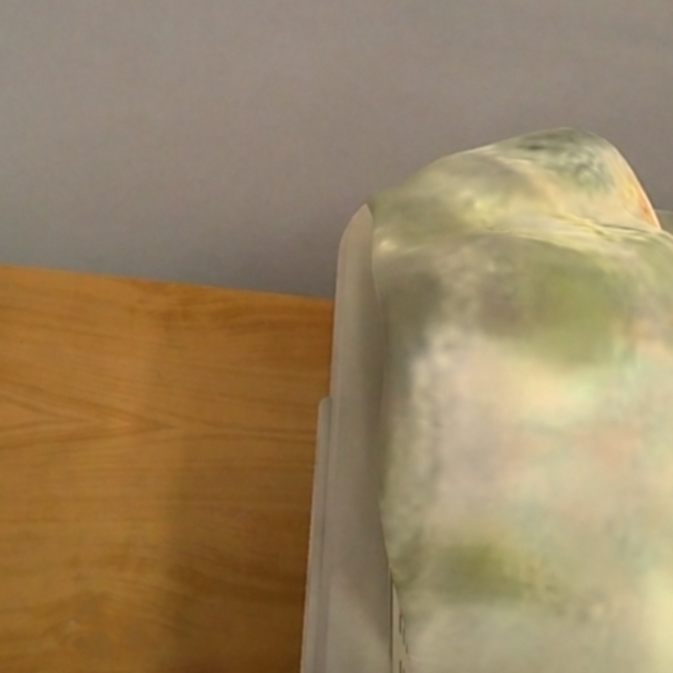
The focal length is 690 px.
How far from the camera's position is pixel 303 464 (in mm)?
273

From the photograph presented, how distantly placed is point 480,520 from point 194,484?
168 mm

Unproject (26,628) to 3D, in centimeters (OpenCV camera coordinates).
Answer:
(-10.2, 9.6, 22.7)

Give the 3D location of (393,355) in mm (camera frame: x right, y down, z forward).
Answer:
(10, 3, 118)

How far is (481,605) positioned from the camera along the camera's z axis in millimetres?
124

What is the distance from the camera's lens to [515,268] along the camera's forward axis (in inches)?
4.76

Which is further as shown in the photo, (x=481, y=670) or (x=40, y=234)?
(x=40, y=234)

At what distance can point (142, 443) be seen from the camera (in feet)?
0.884

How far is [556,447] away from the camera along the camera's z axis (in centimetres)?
11.6

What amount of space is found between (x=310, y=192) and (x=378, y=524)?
17.4 centimetres

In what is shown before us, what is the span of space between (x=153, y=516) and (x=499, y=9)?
0.212 m

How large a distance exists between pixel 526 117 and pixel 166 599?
0.218 meters

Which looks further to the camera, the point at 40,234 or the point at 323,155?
the point at 40,234

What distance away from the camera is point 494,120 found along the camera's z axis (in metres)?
0.260

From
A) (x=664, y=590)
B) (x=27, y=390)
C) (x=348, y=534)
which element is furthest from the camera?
(x=27, y=390)

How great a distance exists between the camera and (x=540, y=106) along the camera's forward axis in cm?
25.4

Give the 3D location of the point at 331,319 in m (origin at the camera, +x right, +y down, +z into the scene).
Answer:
(-0.002, -0.008, 0.316)

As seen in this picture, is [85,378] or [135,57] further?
[85,378]

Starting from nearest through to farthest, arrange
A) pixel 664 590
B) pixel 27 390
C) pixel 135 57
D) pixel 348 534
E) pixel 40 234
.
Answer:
1. pixel 664 590
2. pixel 348 534
3. pixel 135 57
4. pixel 27 390
5. pixel 40 234

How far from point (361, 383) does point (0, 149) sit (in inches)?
7.67

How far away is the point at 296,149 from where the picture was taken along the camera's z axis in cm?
27.5

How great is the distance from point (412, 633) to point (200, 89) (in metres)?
0.204

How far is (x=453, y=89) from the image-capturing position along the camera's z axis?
0.251m
